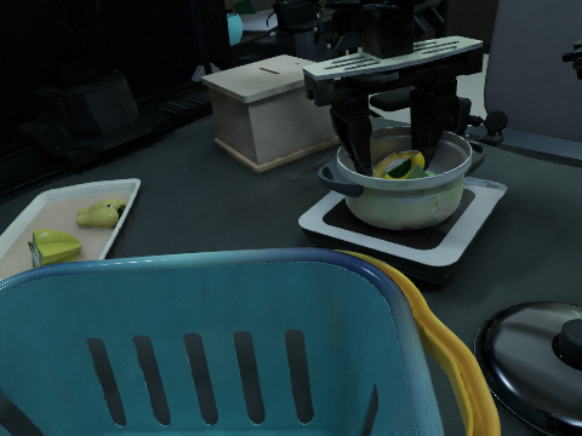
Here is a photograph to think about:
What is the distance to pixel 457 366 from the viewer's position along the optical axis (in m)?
0.186

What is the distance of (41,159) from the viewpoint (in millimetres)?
772

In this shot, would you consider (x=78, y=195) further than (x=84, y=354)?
Yes

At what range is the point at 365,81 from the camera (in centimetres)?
36.5

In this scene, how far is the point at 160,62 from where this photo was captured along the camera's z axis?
100.1 centimetres

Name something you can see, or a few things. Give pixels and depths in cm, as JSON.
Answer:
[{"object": "white pot", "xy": [416, 211], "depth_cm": 38.7}, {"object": "teal basket", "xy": [49, 336], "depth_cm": 26.4}]

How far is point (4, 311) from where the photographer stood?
24.7cm

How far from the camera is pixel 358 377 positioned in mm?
250

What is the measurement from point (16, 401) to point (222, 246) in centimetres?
25.6

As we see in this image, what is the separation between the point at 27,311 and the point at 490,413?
242 millimetres

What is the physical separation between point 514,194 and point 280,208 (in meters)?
0.257

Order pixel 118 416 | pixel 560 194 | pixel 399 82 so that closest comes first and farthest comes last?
1. pixel 118 416
2. pixel 399 82
3. pixel 560 194

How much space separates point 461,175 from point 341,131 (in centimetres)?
11.3

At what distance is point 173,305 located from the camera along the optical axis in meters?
0.257

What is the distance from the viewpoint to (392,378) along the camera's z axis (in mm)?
195

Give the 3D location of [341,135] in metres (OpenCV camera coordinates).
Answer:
(0.046, -0.077, 0.425)

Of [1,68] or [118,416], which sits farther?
[1,68]

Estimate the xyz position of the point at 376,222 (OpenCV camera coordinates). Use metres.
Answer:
(0.075, 0.004, 0.405)
